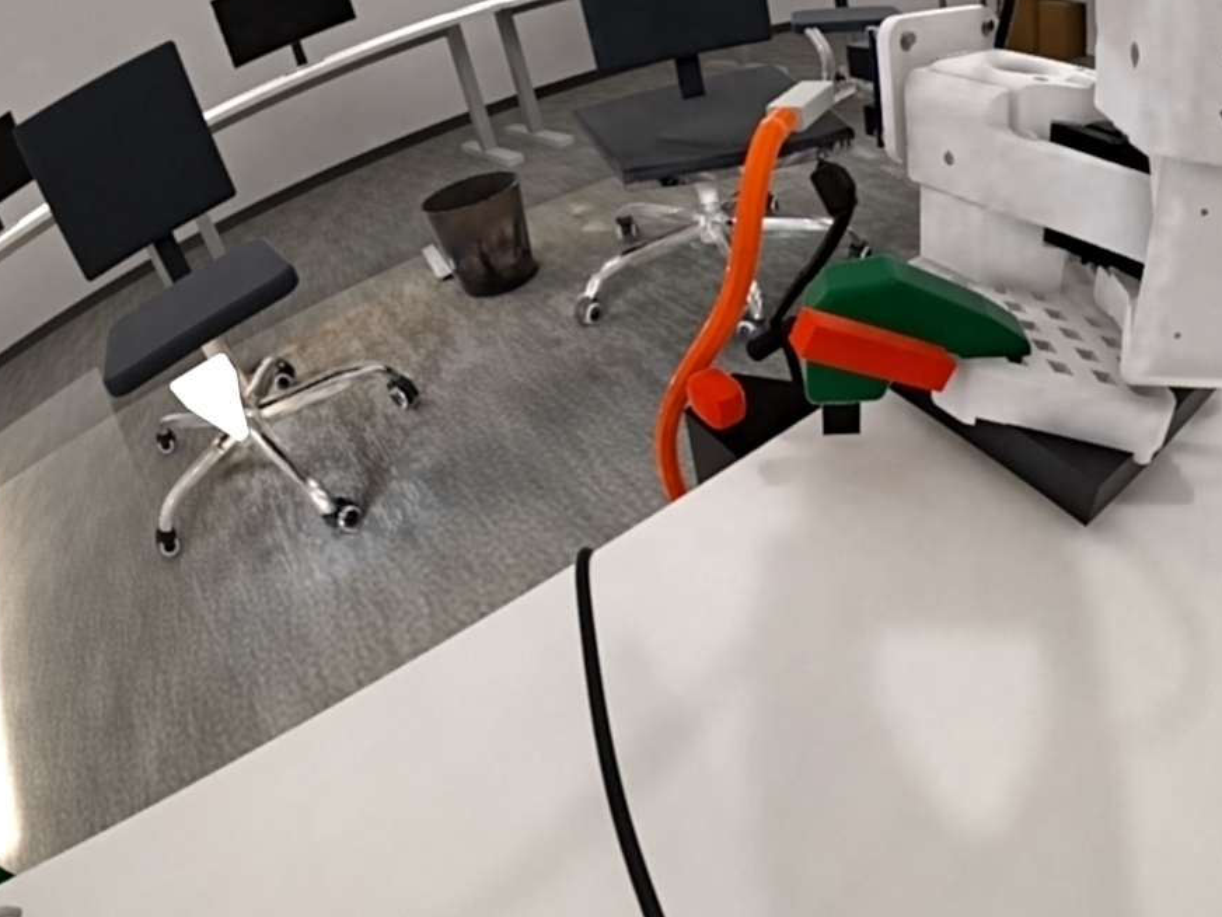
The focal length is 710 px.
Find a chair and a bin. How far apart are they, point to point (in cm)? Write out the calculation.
Chair: pixel (107, 153), depth ≈ 124.7 cm
Bin: pixel (472, 213), depth ≈ 178.3 cm
Offset in the image plane ≈ 80.0 cm
Depth offset = 178.3 - 124.7 = 53.6 cm
Distance = √(offset in the image plane² + depth offset²) = √(80.0² + 53.6²) = 96.3 cm
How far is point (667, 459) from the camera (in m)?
0.229
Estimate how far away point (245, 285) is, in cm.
126.3
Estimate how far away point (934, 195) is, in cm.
16.9
